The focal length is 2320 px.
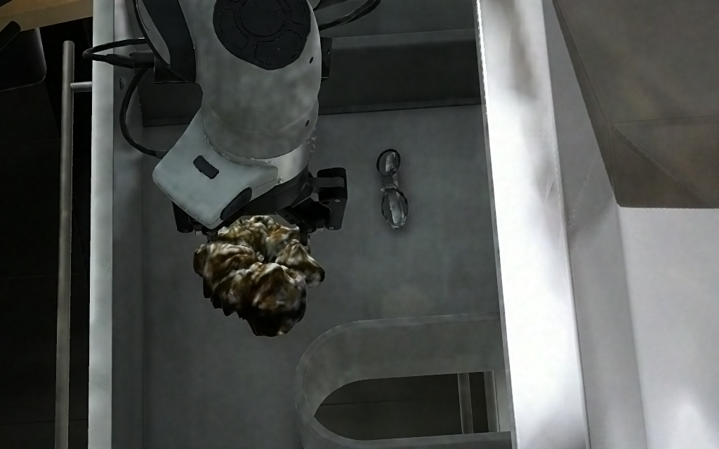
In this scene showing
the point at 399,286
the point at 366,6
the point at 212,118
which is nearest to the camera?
the point at 212,118

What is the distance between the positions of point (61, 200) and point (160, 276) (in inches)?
6.73

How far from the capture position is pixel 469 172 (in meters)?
2.078

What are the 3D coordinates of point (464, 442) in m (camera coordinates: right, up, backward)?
(0.084, -0.175, -1.858)

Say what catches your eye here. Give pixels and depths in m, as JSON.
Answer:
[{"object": "silver barrette", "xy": [389, 177], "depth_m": 2.058}]

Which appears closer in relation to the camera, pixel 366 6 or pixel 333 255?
pixel 366 6

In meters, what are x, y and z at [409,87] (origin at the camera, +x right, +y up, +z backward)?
(0.046, 0.125, -2.103)

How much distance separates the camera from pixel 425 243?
204.1 cm

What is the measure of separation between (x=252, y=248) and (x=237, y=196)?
0.191m

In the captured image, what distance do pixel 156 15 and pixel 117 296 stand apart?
0.860 feet

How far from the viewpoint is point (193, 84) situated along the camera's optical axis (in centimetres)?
209.0

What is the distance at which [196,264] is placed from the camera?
6.242ft

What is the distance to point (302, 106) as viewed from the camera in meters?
1.677

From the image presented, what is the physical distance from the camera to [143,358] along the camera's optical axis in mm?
1994

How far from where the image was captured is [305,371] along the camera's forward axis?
74.71 inches

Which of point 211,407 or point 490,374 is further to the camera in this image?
point 490,374

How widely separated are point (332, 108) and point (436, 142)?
102mm

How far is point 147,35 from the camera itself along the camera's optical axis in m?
1.731
